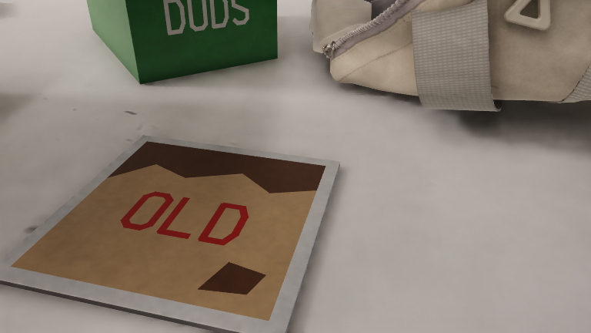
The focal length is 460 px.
The direct distance between point (188, 219) and the flat rectangular panel at (210, 252) works out to 24 mm.
Between point (490, 216) and point (251, 55), the distance is 236 mm.
Of point (435, 183) and the flat rectangular panel at (210, 252), the more remote from the camera is point (435, 183).
The estimated depth of point (251, 55) from the camera is 376 mm.
